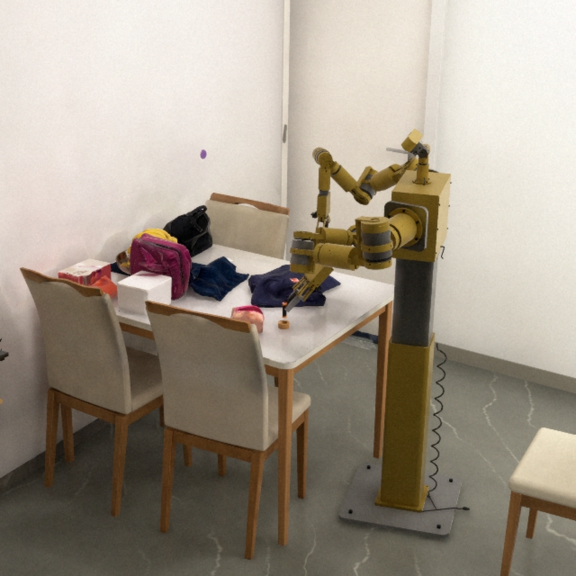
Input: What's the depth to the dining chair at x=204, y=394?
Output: 390 cm.
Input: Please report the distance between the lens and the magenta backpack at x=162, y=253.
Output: 420 cm.
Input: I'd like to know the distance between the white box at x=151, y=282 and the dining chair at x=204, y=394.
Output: 53 cm.
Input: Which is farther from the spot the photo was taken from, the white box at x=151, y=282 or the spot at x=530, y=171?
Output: The spot at x=530, y=171.
